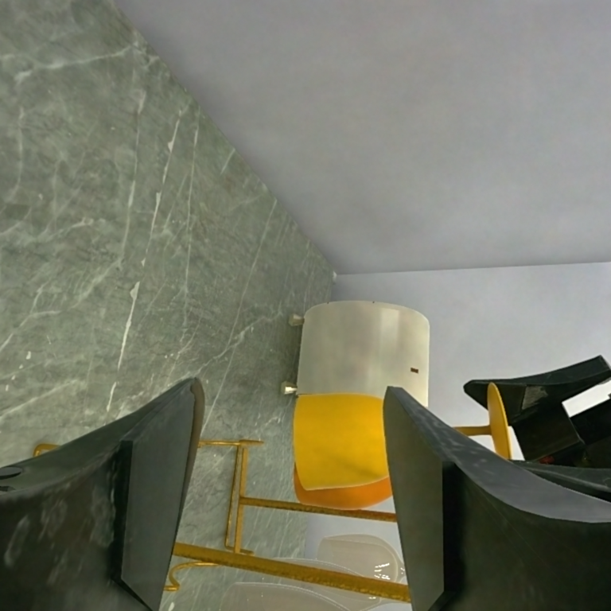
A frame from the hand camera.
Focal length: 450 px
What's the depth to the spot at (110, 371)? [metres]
0.466
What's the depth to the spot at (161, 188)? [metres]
0.542
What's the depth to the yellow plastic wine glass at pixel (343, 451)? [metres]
0.357
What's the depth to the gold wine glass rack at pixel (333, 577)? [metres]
0.316
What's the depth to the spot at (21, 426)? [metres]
0.379
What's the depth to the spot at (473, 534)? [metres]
0.078
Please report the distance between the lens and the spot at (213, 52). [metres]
0.543
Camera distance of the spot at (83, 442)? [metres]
0.090
